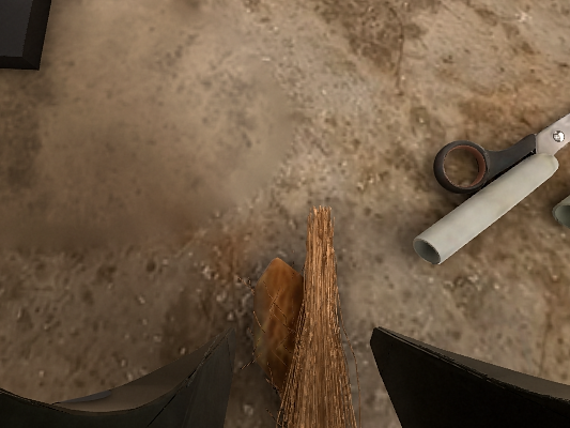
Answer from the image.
Q1. Is point (467,214) farther from the camera than point (312,363), or is it the other way around? Tell me briefly.
A1. Point (467,214) is the farther one.

Q2. Tell me the distance from the camera to point (403,395). Report lengths in m. Tell me briefly.
A2. About 0.093 m.

Q3. What's the depth of point (283,382) in this frame, in m? Tell me briefly.
A3. 0.118 m or so.

